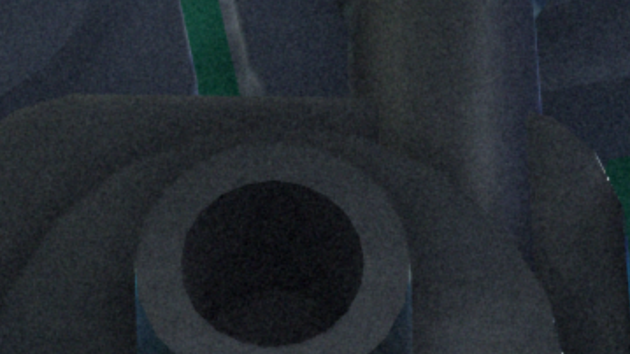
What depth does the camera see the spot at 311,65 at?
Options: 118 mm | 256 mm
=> 118 mm
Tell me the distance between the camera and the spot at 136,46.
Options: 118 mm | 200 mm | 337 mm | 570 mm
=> 118 mm
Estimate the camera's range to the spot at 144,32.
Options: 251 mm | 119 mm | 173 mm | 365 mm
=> 119 mm
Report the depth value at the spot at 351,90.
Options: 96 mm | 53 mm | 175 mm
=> 96 mm
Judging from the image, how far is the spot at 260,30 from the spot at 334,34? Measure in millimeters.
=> 6 mm
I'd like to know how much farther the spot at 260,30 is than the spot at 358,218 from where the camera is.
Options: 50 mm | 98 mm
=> 50 mm
